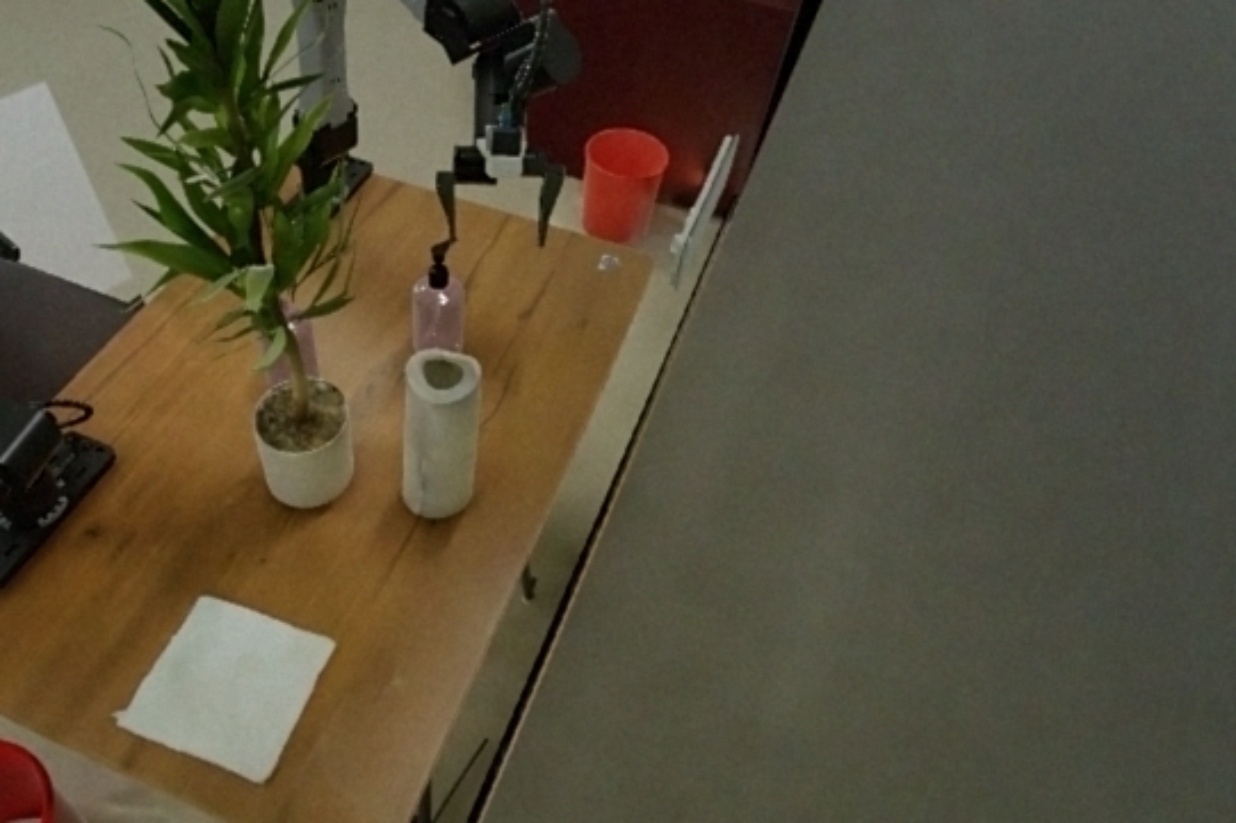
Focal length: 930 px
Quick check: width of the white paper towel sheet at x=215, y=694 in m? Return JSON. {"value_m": 0.154}
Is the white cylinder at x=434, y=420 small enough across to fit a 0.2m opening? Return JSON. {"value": true}
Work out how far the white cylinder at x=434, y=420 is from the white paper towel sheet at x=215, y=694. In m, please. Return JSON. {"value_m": 0.336}
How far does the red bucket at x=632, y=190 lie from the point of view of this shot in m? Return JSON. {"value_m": 2.266}
